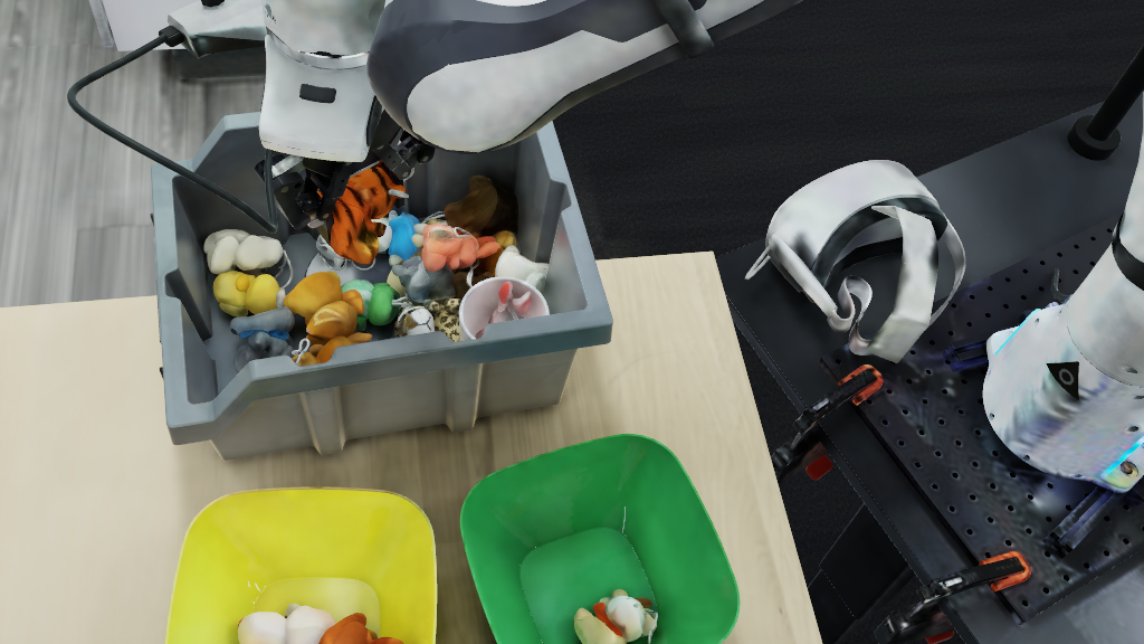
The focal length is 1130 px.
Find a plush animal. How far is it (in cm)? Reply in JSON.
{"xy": [615, 622], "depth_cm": 91.6}
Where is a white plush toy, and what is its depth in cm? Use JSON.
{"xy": [229, 247], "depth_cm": 105.0}
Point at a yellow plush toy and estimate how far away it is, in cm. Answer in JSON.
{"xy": [261, 290], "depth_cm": 103.9}
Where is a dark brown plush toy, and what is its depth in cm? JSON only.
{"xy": [497, 206], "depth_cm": 108.7}
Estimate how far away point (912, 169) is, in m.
2.455
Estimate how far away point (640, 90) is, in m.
2.505
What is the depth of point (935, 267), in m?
1.026
